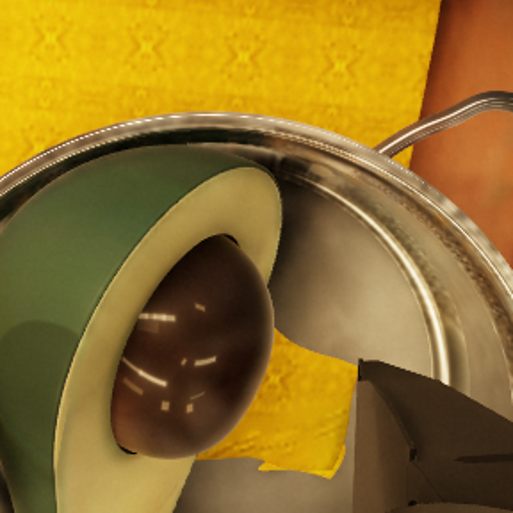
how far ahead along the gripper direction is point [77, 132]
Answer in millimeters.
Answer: 27
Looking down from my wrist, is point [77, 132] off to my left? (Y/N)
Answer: Y
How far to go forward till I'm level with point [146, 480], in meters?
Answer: 0.009
